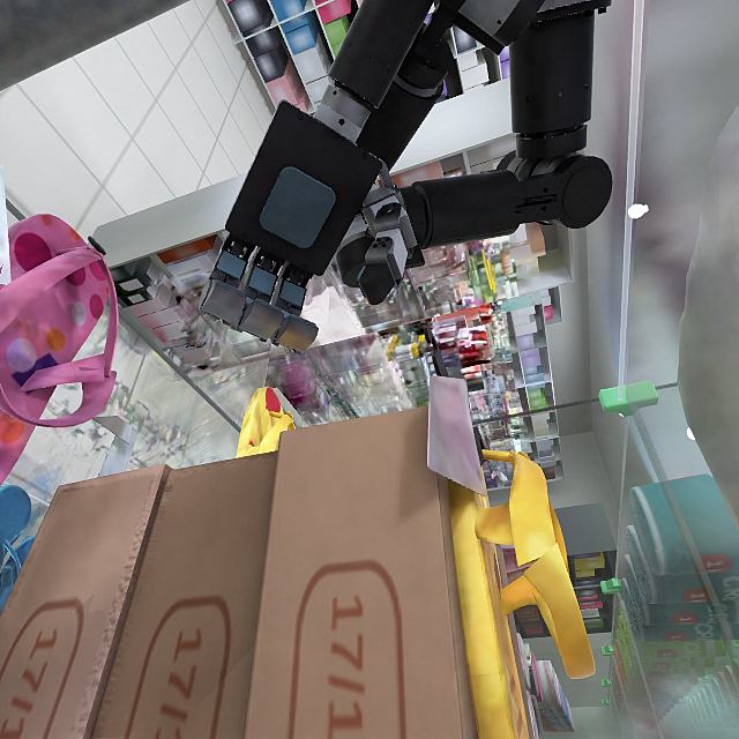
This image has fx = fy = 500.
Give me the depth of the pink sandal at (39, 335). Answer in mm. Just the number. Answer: 238
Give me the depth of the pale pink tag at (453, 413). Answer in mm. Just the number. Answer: 188
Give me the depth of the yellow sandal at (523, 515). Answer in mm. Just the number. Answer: 169
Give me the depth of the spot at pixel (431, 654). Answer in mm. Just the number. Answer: 143
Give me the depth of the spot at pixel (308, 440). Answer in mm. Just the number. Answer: 203
